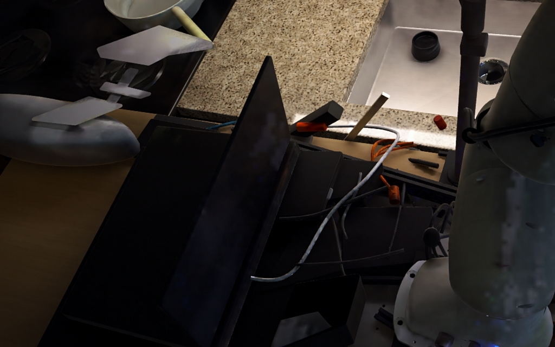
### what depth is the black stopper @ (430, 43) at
About 159.1 cm.

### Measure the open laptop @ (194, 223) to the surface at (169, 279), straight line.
About 7.8 cm.

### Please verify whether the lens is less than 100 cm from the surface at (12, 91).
No.

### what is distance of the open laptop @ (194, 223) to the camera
About 79.3 cm.

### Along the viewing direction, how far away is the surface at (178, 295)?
About 78.5 cm.

